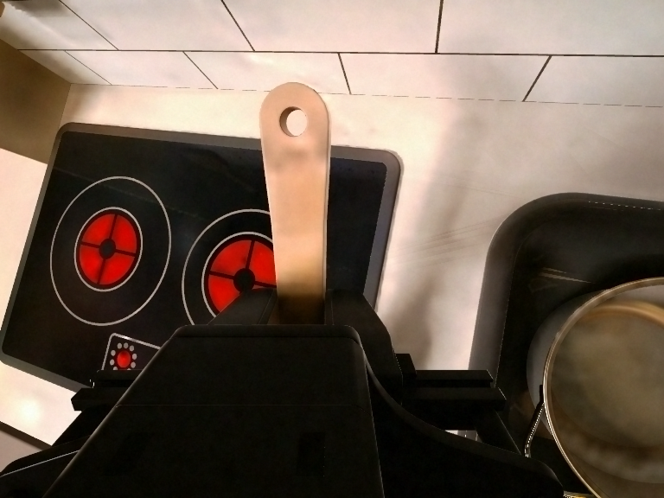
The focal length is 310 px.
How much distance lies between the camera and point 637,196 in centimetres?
15.4

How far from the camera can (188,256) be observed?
0.681 feet

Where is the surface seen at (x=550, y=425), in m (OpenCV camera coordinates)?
(0.109, 0.088, 0.157)

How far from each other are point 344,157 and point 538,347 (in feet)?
0.527

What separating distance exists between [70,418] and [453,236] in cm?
28.2

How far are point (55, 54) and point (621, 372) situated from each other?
43.1 cm

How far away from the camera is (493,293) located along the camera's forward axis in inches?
6.28

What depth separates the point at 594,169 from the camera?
160 mm

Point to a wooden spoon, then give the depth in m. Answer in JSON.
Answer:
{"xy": [306, 283], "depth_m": 0.101}

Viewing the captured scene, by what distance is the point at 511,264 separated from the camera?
160 mm

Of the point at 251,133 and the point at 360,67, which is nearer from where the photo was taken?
the point at 360,67

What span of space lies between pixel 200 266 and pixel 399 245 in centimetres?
12.7

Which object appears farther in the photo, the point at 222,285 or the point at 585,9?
the point at 222,285

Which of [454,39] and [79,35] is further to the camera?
[79,35]

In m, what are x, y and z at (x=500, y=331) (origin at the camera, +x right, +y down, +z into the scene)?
(0.084, 0.041, 0.157)

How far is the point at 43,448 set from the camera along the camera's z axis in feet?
1.208

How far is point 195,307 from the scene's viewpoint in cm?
20.1

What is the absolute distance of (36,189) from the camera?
0.256 m
